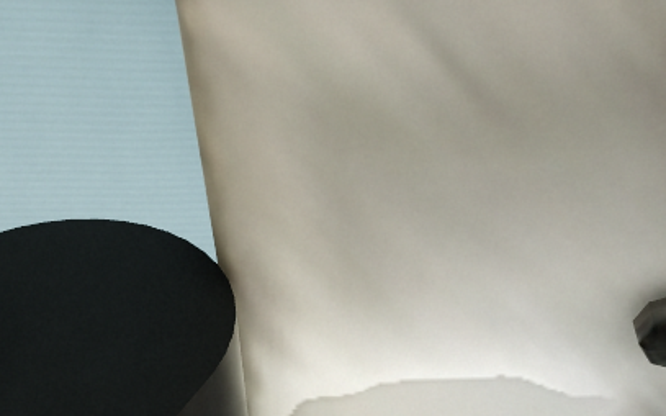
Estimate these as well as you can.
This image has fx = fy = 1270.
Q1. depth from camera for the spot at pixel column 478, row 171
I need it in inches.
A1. ~3.2 in

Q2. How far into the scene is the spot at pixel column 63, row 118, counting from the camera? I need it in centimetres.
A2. ~18.0 cm

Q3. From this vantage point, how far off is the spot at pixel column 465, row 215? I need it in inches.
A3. ~3.3 in

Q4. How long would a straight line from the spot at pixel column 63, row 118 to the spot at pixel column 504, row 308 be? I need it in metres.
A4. ~0.104 m

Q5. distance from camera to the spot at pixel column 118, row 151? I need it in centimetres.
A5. ~18.5 cm

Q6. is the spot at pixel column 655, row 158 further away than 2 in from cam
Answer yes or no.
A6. yes

